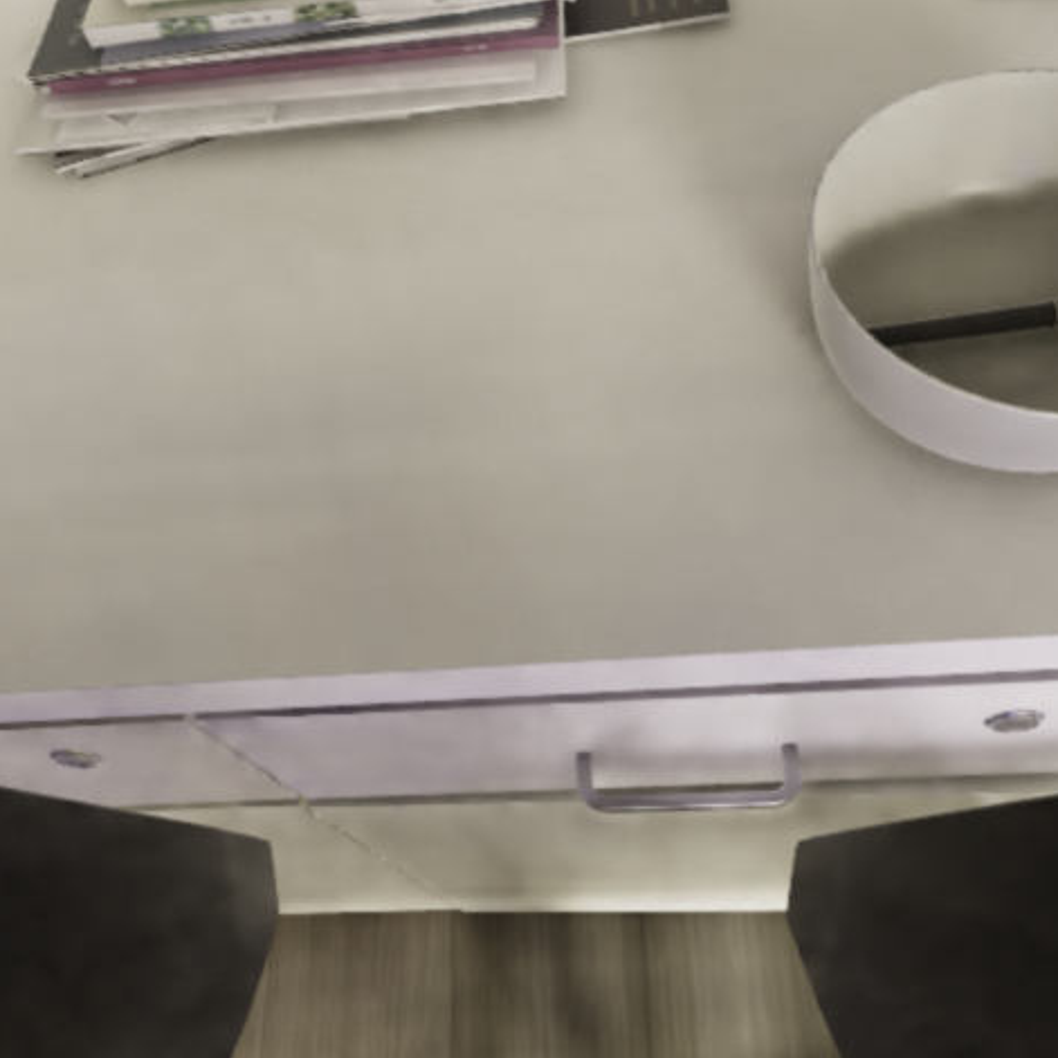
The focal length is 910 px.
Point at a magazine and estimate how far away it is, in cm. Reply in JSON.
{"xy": [362, 79], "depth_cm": 48.1}
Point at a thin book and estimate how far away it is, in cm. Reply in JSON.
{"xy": [178, 21], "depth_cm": 48.5}
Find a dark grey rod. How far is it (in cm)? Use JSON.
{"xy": [984, 326], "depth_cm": 36.4}
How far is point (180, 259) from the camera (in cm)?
47.4
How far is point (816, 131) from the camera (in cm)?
45.7
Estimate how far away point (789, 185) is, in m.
0.443
